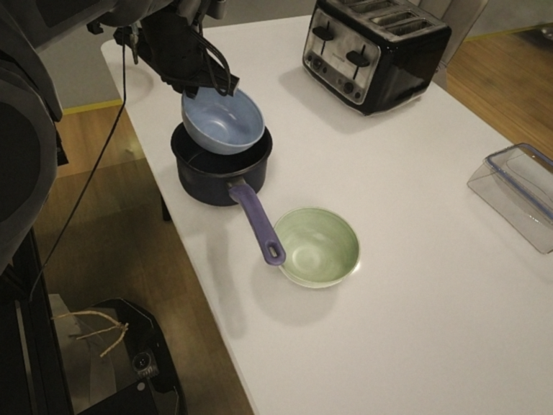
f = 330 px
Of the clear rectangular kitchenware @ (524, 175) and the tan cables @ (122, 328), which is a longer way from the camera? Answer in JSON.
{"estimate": "clear rectangular kitchenware"}
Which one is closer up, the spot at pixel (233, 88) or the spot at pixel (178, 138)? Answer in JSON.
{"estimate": "spot at pixel (233, 88)"}
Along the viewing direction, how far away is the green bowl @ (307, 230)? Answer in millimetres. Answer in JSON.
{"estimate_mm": 547}
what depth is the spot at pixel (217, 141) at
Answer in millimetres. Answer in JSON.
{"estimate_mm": 467}
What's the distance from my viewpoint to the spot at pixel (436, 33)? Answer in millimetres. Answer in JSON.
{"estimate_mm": 711}
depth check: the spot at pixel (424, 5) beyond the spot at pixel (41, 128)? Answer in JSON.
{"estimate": true}
